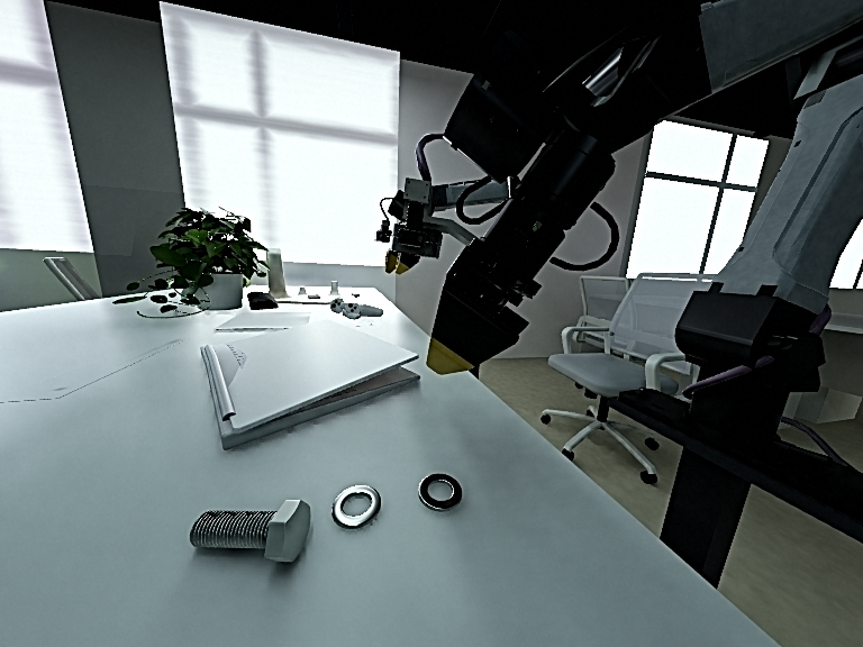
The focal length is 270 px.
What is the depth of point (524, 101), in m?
0.178
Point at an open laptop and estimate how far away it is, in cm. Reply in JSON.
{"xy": [264, 386], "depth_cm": 34.6}
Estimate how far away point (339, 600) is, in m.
0.150
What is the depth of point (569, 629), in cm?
14.2
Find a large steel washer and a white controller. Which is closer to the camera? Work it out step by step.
Large steel washer: pixel (433, 504), depth: about 20.9 cm
White controller: pixel (356, 310), depth: about 95.7 cm
Compare the depths: 20.9 < 95.7
Closer: large steel washer
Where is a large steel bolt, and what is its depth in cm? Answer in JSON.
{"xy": [224, 527], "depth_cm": 16.9}
